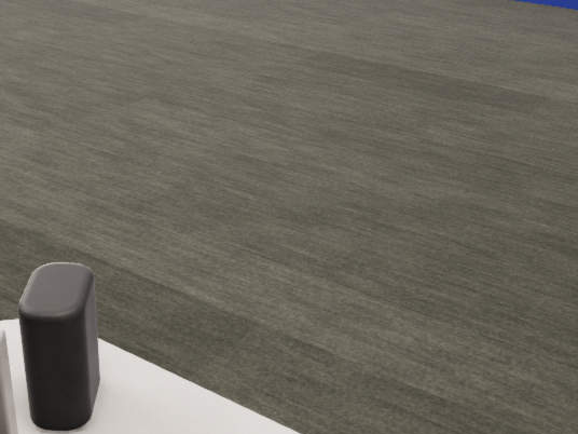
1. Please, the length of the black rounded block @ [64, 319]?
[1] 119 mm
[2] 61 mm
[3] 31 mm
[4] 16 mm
[1] 119 mm
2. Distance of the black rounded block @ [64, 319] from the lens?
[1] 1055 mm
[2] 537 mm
[2] 537 mm
